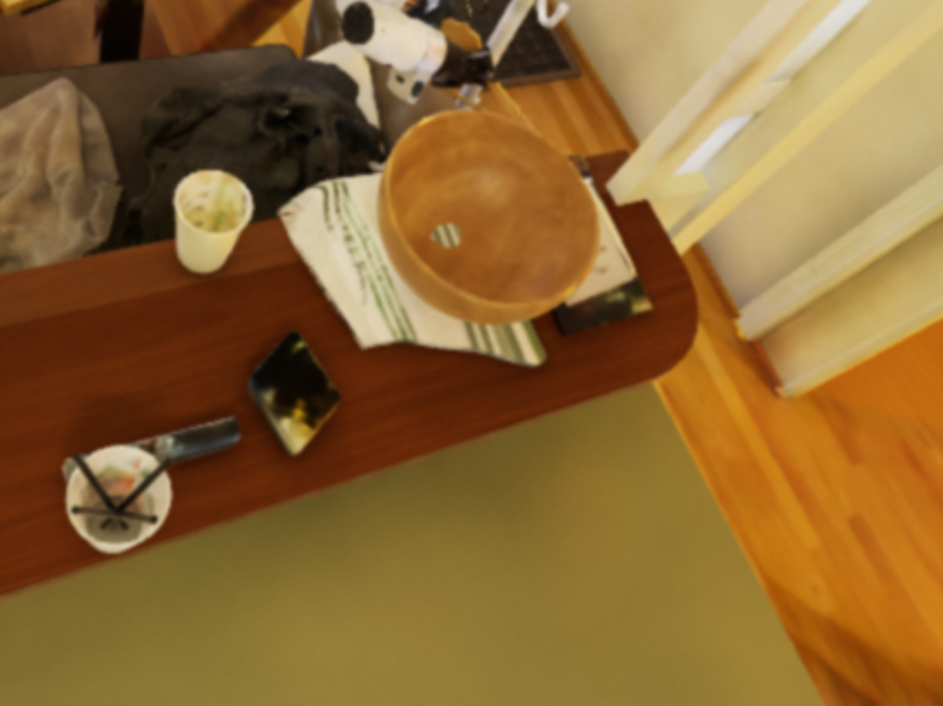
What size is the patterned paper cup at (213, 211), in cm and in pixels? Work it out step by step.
Actual span: about 12.0 cm
Opposite edges: (213, 170), (213, 270)
Span in pixels = 270 - 170 = 100 px
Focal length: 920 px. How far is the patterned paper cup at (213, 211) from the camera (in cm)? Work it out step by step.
Depth = focal length * actual span / span in pixels = 920 * 12.0 / 100 = 110.4 cm
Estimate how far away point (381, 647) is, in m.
1.099
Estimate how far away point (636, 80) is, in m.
2.895
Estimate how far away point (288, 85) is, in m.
1.800
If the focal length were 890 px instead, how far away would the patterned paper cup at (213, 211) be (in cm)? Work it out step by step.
Depth = focal length * actual span / span in pixels = 890 * 12.0 / 100 = 106.8 cm
